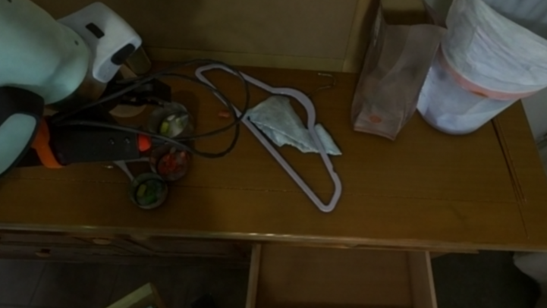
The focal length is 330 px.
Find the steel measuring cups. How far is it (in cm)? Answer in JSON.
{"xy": [133, 190], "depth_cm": 62.6}
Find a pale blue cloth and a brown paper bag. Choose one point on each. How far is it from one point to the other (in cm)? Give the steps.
Pale blue cloth: pixel (289, 123), depth ≈ 69.9 cm
Brown paper bag: pixel (381, 109), depth ≈ 65.2 cm
Gap in the image plane ≈ 18.6 cm
Depth gap = 69.9 - 65.2 = 4.7 cm
Straight-line distance = sqrt(gap in the image plane^2 + depth gap^2) = sqrt(18.6^2 + 4.7^2) = 19.2 cm
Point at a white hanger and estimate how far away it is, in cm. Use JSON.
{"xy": [305, 102], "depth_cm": 74.6}
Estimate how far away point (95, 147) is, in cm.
37.5
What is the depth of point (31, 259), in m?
1.277
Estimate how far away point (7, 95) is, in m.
0.262
